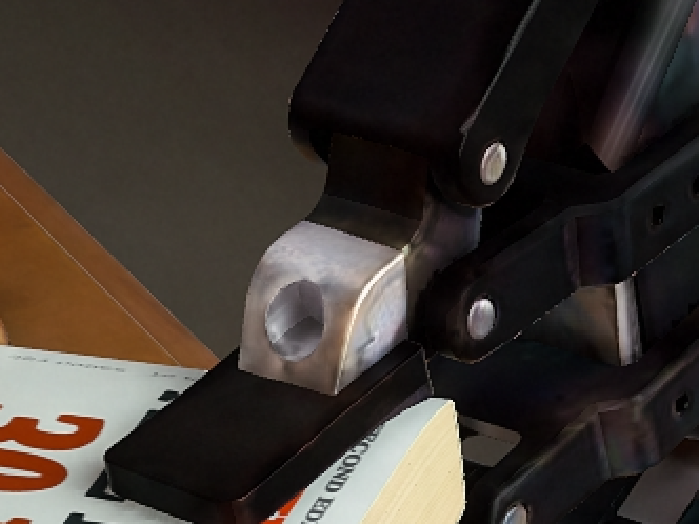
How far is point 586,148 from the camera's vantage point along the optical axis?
1.676ft

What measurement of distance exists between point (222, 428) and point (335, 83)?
0.044 metres

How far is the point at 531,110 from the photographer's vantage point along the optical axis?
48.8cm

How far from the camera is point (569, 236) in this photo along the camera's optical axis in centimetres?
50.0

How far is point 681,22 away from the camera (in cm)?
51.5

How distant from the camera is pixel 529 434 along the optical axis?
20.10 inches

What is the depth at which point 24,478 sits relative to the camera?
19.04 inches

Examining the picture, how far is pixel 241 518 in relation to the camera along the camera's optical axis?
0.467m

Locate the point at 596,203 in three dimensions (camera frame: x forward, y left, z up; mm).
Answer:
(500, -30, 7)

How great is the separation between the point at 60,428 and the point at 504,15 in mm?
72

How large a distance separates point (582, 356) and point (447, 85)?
0.177 ft

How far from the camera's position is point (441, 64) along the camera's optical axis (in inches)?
19.12

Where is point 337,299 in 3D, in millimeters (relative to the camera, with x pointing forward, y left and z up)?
(481, 1, -4)

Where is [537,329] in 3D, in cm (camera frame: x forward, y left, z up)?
(53.0, -2.4, -0.9)

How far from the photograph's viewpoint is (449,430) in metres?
0.490
